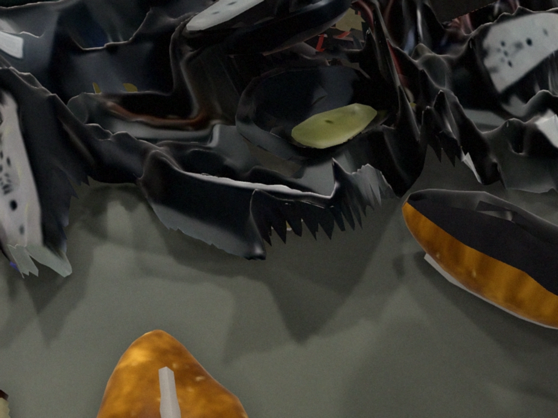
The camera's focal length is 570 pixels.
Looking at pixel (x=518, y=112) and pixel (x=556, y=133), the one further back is pixel (x=518, y=112).
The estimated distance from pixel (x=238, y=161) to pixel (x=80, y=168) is 6.8 cm.
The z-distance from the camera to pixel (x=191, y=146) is 24.0 cm.
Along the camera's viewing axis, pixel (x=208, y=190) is 19.7 cm out.
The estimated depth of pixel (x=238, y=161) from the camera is 24.5 cm.
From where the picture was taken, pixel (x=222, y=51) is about 22.4 cm away.
